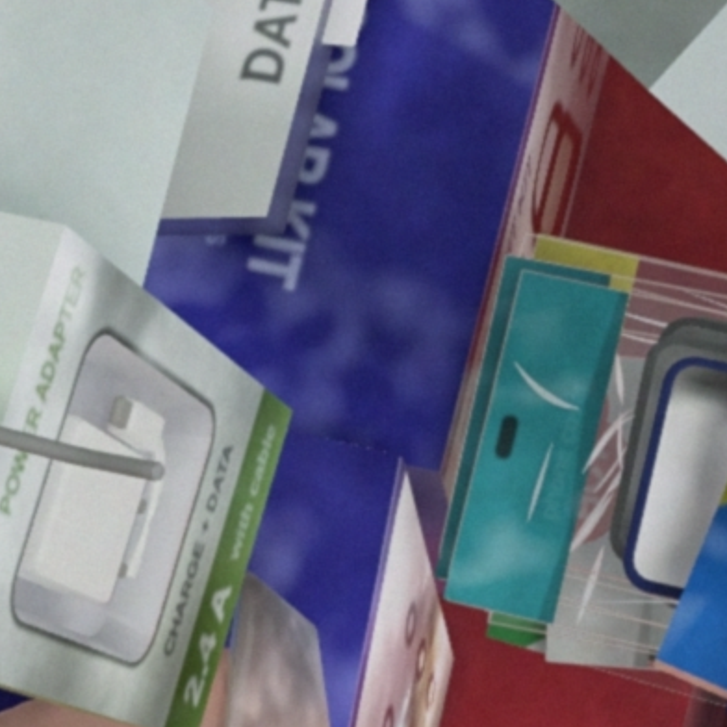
### Determine whether the spot at pixel (219,483) or the spot at pixel (433,138) is closer to the camera.
The spot at pixel (219,483)

### Need depth of the spot at pixel (282,542) from the camera. No need to be exact. Say it as you would aloud.
Thirty inches

### Can you tell how far the spot at pixel (707,128) is from the camera? No need to be exact. Say it as you would aloud.
Twenty inches

### Where along the depth axis is the spot at pixel (67,28), counting from the camera? No need to be exact. Say it as you would aloud.
Twenty-two inches

### distance the spot at pixel (219,483) and the spot at pixel (67,28)
No need to be exact. Say it as you would aloud.
Five inches

### How far does the spot at pixel (369,659) lie from the point of view of this shot? No need to be exact. Say it as you would aloud.
Thirty inches

### Checking: how far is the spot at pixel (184,186) from my camera right now? No need to be exact. Say it as you would aloud.
Thirty-one inches

